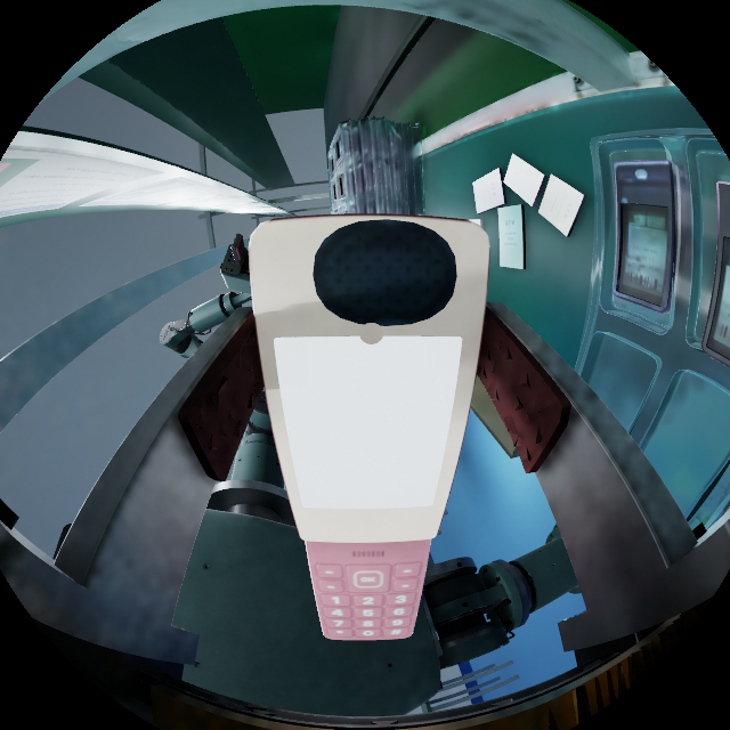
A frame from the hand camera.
Which is nearer in depth, the flip phone at <376, 300> or the thin rectangular block at <509, 227>?
1: the flip phone 2: the thin rectangular block
1
Any idea how far the thin rectangular block at <509, 227> is from the spot at <324, 421>?
1: 56.2 centimeters 2: 33.6 centimeters 3: 12.0 centimeters 4: 20.0 centimeters
2
Which lies at the greater depth: the spot at <300, 443> or the spot at <240, 527>?
1: the spot at <240, 527> 2: the spot at <300, 443>
1
